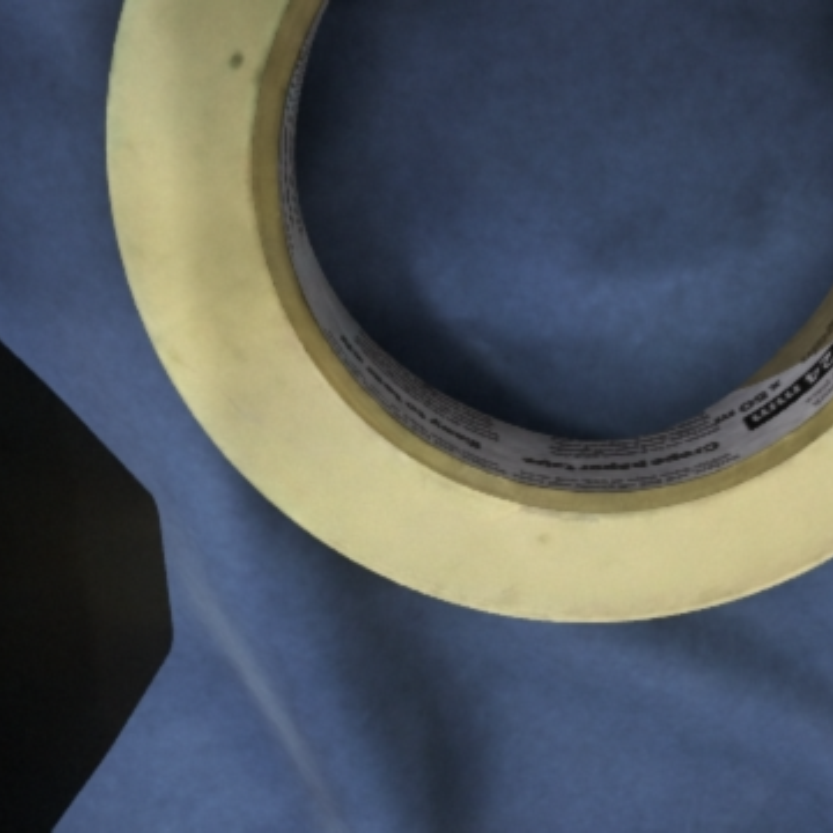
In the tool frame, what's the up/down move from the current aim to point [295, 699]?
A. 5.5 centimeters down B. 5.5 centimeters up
A.
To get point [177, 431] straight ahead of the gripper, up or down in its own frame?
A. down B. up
A.
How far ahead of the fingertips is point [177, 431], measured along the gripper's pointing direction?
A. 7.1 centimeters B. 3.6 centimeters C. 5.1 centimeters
A.
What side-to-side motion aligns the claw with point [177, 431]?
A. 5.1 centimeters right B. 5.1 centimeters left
B.
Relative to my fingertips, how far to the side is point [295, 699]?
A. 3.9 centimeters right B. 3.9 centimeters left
B.
